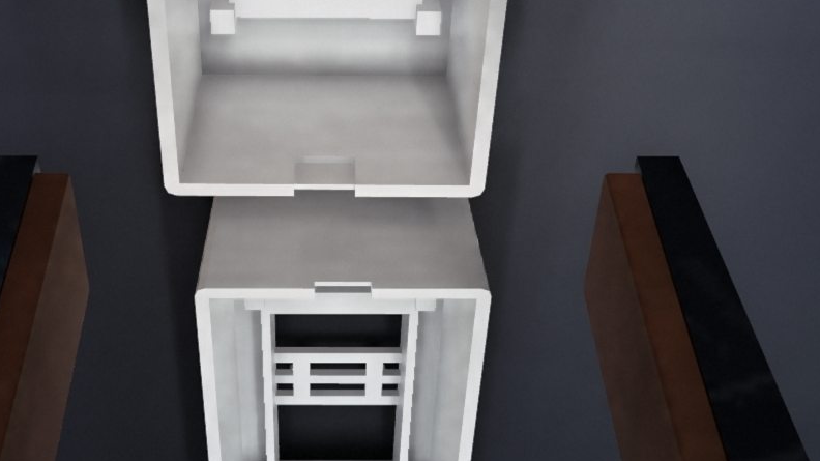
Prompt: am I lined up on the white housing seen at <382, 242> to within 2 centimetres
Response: no

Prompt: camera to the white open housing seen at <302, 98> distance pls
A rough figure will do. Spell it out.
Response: fifteen centimetres

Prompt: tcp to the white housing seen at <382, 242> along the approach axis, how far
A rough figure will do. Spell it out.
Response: three centimetres

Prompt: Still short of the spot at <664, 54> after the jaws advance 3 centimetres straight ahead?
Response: yes

